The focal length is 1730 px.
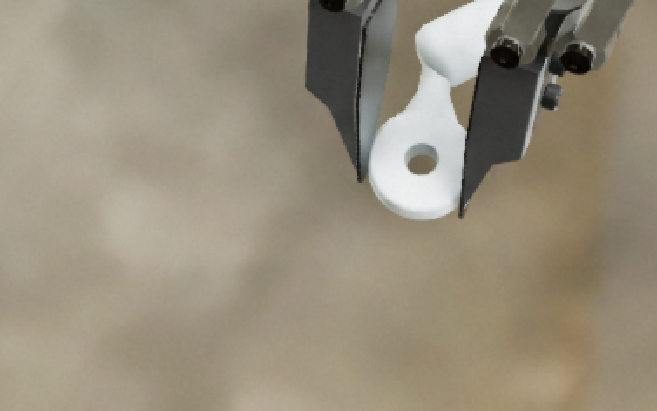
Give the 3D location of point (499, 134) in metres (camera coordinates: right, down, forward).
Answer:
(0.033, -0.014, 0.335)

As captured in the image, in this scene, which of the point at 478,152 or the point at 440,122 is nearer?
the point at 478,152

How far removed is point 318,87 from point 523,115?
4.3cm

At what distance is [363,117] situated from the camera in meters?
0.355

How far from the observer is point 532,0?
293 mm

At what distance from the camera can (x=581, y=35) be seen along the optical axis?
11.60 inches

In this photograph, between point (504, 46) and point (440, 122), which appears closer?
point (504, 46)

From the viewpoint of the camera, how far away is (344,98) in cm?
34.5

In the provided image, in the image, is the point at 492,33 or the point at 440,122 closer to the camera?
the point at 492,33

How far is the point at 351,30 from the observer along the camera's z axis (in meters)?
0.329

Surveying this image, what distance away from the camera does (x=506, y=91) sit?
325 millimetres

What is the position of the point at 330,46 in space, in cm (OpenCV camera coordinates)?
(0.0, -3.1, 33.5)

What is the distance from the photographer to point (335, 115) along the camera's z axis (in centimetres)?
35.3

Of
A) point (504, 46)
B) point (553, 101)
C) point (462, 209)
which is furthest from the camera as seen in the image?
point (462, 209)

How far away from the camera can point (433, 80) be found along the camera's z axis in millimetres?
373

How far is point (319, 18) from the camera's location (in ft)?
1.084

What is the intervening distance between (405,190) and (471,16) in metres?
0.041

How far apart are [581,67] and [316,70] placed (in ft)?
0.195

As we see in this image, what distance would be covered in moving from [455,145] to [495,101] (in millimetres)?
41

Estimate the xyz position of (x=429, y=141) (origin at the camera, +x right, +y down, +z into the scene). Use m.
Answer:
(0.021, -0.014, 0.370)

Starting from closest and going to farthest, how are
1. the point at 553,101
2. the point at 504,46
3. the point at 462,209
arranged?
the point at 504,46
the point at 553,101
the point at 462,209
